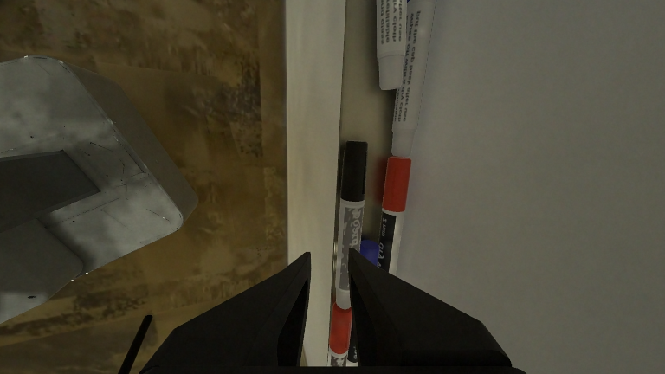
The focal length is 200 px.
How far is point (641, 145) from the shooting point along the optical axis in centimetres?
6.4

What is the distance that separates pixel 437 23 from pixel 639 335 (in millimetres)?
169

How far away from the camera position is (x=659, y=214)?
2.41 inches

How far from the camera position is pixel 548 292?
8.6 centimetres

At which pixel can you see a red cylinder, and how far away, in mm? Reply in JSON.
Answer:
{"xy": [339, 335], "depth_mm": 170}

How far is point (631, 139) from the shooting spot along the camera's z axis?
0.214 feet

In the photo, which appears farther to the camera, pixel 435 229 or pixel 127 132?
pixel 127 132

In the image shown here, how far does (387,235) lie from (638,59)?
5.43 inches

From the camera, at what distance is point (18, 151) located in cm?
47.3

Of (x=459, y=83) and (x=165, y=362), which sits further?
(x=459, y=83)

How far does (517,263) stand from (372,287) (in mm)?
85

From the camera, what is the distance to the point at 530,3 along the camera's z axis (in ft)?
0.28

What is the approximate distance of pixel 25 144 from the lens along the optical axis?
1.549 ft

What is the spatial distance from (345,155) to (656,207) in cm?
12.1

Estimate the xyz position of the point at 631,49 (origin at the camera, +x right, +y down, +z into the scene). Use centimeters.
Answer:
(9.5, -4.4, 6.4)

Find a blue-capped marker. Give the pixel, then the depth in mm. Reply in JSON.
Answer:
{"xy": [416, 17], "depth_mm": 125}

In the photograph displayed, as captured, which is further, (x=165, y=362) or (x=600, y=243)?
(x=600, y=243)

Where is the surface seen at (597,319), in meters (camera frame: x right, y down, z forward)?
(0.097, 0.048, 0.074)

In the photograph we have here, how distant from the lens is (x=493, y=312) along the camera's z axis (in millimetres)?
107
